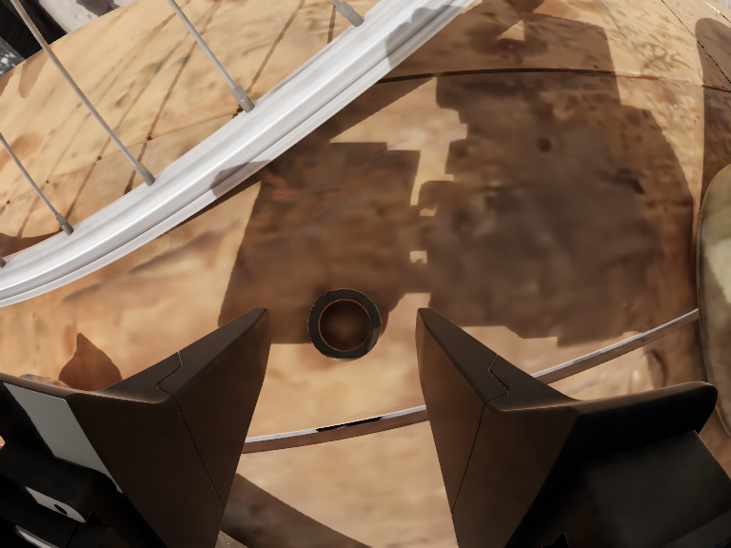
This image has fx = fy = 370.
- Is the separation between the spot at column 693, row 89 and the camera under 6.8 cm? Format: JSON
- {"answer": false}
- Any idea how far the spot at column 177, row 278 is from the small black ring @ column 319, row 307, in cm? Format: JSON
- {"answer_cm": 6.2}
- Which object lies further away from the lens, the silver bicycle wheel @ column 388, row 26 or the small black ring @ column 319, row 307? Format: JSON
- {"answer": "small black ring"}
